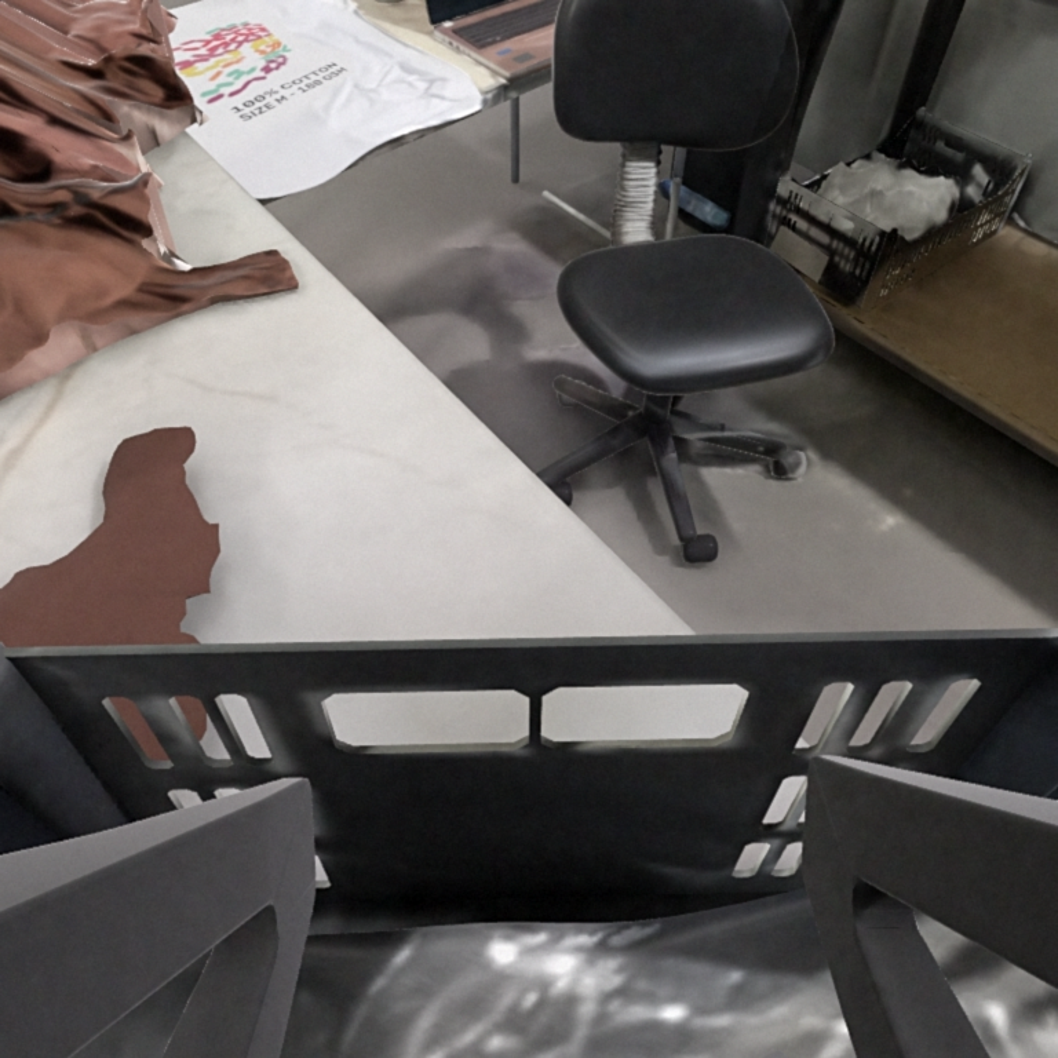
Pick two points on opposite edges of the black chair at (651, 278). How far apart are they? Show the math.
Actual size ≈ 41.3 cm
Endpoints: (559, 275), (805, 284)
Apparent size = √((805 - 559)² + (284 - 275)²) = 246 px
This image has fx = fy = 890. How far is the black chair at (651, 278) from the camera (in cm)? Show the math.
Depth = focal length × actual size / apparent size = 890 × 41.3 / 246 = 149.4 cm
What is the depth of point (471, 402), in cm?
183.1
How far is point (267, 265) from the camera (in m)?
0.586
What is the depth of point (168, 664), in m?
0.206
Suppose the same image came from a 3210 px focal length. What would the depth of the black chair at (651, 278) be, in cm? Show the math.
Depth = focal length × actual size / apparent size = 3210 × 41.3 / 246 = 538.9 cm
